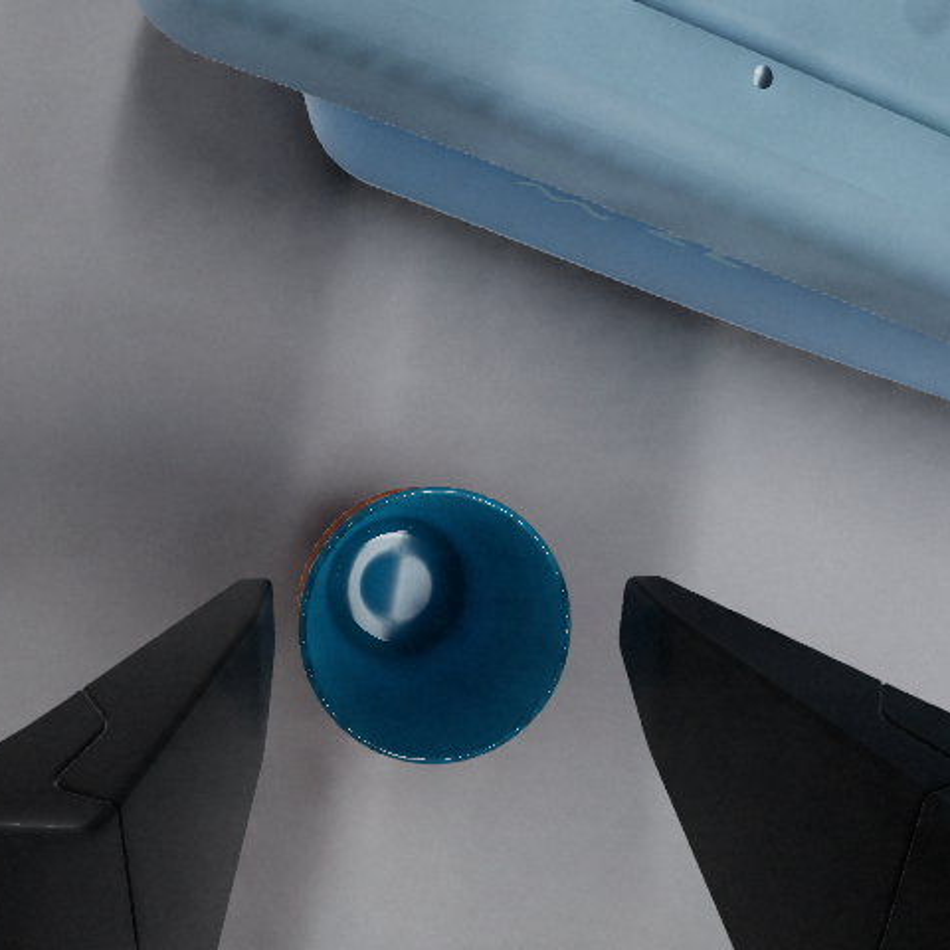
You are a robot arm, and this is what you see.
Edge to edge, how wide is the blue cup near <394, 584> (cm)? No need to be exact.

Close to 4 cm.

